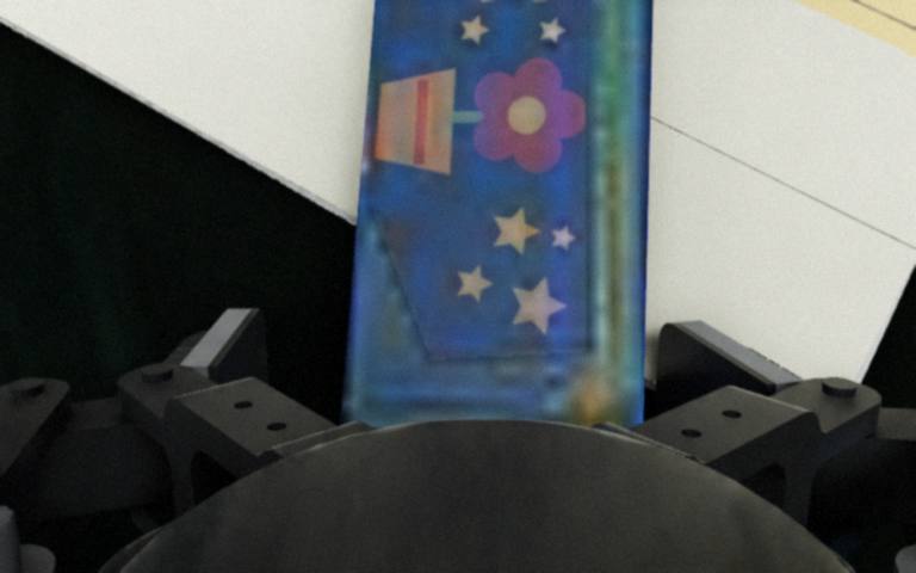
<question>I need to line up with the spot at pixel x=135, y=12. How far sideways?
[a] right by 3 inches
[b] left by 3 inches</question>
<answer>b</answer>
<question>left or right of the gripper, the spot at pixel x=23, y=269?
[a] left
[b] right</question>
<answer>a</answer>
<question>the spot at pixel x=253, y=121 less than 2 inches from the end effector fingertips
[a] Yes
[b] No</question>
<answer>b</answer>
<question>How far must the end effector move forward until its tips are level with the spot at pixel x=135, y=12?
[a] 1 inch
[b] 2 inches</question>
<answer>a</answer>
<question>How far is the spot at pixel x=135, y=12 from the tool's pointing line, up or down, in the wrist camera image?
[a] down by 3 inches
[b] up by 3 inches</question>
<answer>b</answer>
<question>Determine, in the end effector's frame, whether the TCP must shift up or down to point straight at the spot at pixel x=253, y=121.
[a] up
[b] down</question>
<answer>a</answer>
